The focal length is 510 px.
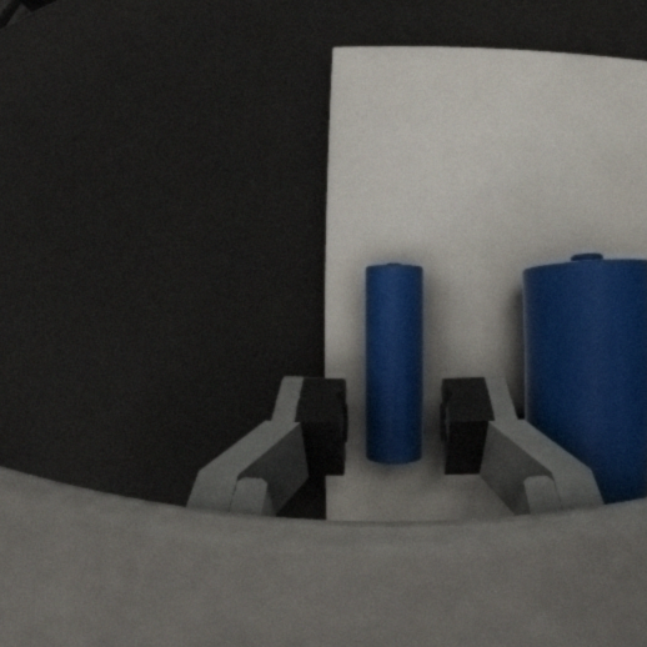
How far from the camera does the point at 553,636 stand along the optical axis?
53mm

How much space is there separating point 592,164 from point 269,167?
0.10 meters

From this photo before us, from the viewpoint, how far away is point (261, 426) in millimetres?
105

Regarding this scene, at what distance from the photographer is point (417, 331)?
0.406 feet

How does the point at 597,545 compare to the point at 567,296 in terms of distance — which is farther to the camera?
the point at 567,296

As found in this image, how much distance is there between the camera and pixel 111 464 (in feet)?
0.52

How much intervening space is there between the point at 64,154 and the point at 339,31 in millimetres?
106

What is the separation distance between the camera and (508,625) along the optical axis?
0.184ft

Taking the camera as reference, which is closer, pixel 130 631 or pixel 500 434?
pixel 130 631

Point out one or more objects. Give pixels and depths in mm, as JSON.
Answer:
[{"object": "thin blue cylinder", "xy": [404, 285], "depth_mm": 122}]

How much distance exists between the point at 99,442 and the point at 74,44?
0.15 meters

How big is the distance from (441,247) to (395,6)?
0.09 meters

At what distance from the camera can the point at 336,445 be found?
109 mm

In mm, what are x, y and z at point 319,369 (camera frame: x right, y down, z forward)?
(-1, 13, 148)

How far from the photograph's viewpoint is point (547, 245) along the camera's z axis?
5.14 inches

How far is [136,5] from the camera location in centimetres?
15.7

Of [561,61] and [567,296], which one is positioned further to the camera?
[561,61]

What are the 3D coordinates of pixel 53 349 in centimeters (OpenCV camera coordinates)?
(-9.4, 1.2, 16.0)
